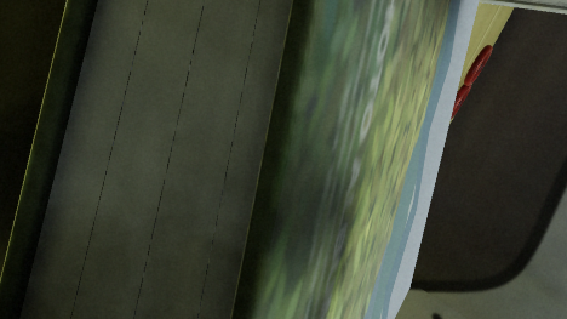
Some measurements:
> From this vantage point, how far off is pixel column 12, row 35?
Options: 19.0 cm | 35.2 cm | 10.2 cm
10.2 cm
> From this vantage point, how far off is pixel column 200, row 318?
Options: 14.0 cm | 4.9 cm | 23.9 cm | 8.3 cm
8.3 cm
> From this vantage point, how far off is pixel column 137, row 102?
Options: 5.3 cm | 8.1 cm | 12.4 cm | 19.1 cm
8.1 cm
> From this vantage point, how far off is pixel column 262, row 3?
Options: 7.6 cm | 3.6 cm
7.6 cm
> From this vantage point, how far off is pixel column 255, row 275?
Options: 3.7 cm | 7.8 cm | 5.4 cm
7.8 cm
